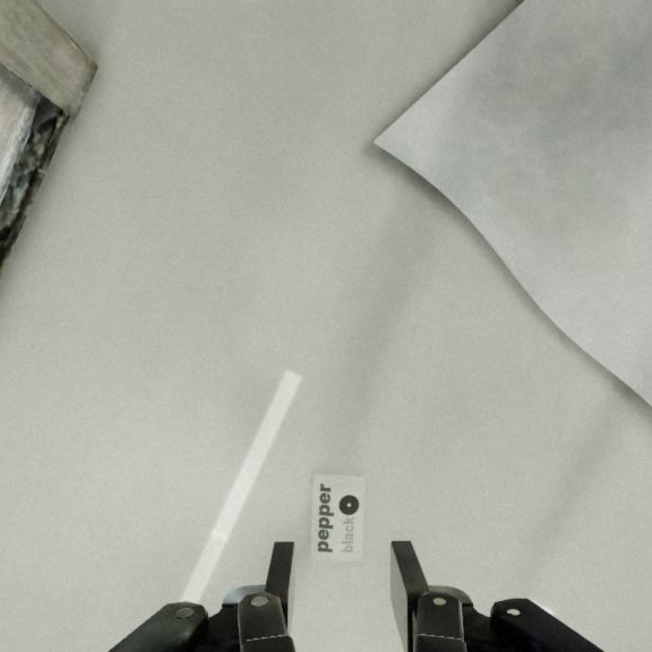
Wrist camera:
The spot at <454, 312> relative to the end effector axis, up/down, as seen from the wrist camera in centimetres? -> Nudge it 9.0 cm up.
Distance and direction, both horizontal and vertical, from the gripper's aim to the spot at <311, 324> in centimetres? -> Jog 1.2 cm to the left and 8.5 cm up.
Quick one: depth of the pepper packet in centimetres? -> The camera is 23.1 cm from the pepper packet.
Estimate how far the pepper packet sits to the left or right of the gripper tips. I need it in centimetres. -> I'd say 0.5 cm to the left.
